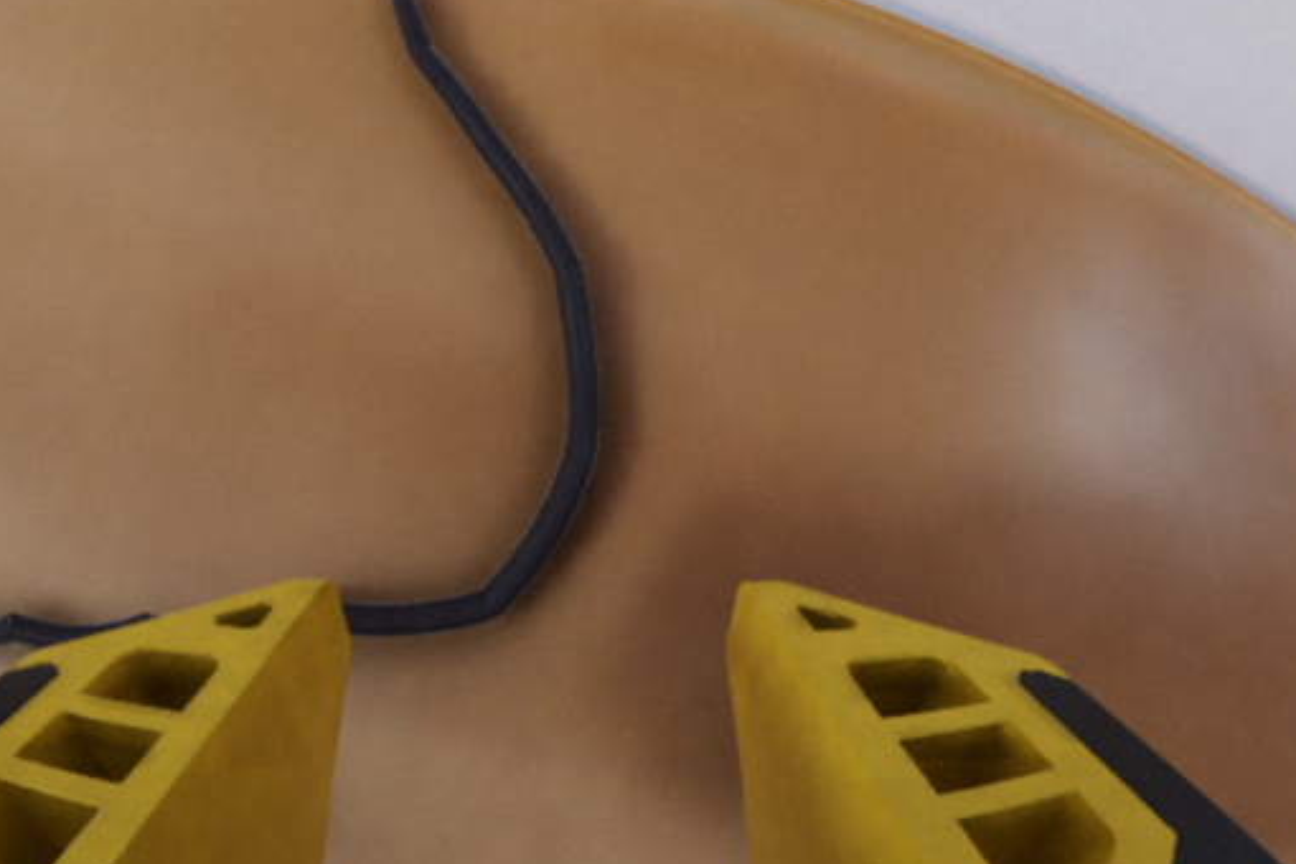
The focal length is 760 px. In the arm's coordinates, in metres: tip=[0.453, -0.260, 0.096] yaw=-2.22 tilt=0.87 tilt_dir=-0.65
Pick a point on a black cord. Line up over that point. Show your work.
Black cord: pixel (405, 616)
Going straight down, the gripper lands at: (542, 621)
Gap right in the picture ≈ -0.024 m
Gap up in the picture ≈ 0.000 m
Picture right, in the arm's axes = (cos(yaw), sin(yaw)) = (cos(-2.22), sin(-2.22)) = (-0.605, -0.797)
Picture up, in the arm's axes = (-sin(yaw), cos(yaw)) = (0.797, -0.605)
Move = gap right * picture right + gap up * picture up = -0.024 * (-0.605, -0.797) + 0.000 * (0.797, -0.605) = (0.015, 0.019) m
Goal = tip + move = (0.453, -0.260) + (0.015, 0.019) = (0.468, -0.241) m
Length of the move = sqrt(0.015^2 + 0.019^2) = 0.024 m
Lined up before the move (within 0.02 m)? 0.024 >= 0.02, so no
